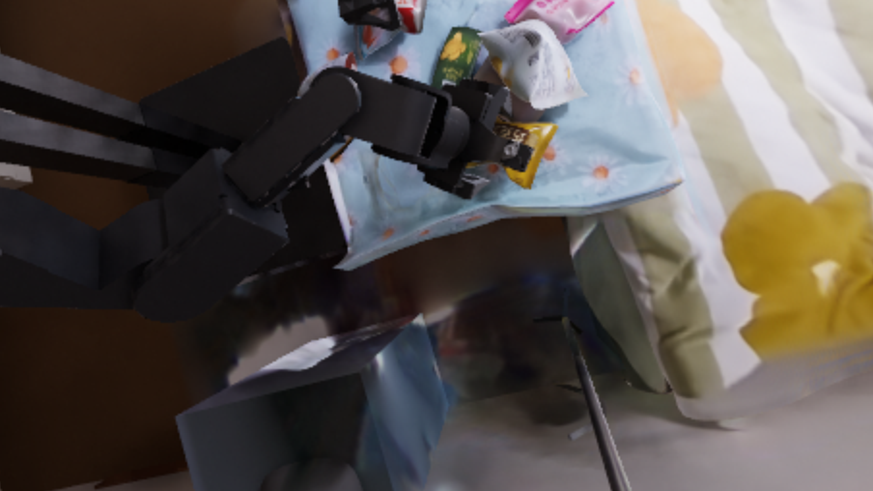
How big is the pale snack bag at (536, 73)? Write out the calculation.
Actual size ≈ 10.5 cm
Endpoints: (511, 25), (553, 105)
Apparent size = sqrt((553 - 511)^2 + (105 - 25)^2) = 90 px
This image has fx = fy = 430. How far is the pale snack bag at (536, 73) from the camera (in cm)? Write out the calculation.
Depth = focal length * actual size / apparent size = 430 * 10.5 / 90 = 50.2 cm
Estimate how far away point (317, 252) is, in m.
1.178
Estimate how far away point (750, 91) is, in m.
0.654
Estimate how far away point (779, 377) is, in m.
0.615
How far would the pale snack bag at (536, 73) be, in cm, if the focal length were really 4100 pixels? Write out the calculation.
Depth = focal length * actual size / apparent size = 4100 * 10.5 / 90 = 478.3 cm
